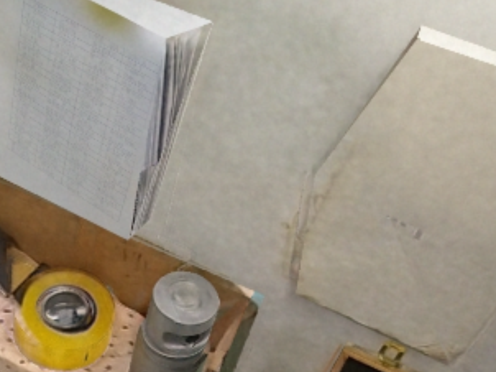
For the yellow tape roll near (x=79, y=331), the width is 0.127 meters.
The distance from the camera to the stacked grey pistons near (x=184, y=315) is 0.875 meters.
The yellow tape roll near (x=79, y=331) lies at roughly 0.984 meters from the camera.
